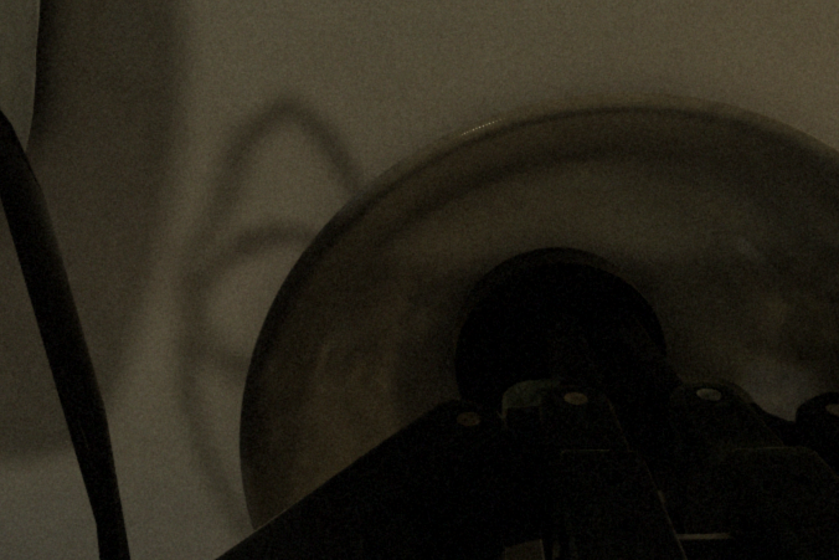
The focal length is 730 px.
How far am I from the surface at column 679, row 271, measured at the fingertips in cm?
About 3.0 cm.
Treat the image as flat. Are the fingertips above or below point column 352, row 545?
Above.
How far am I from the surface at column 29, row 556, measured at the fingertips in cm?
About 16.9 cm.
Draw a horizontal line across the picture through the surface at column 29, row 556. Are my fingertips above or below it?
Above.
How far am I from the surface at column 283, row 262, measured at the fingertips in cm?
About 7.8 cm.
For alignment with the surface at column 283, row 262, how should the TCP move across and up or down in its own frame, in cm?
Left 7.4 cm / up 1.6 cm.
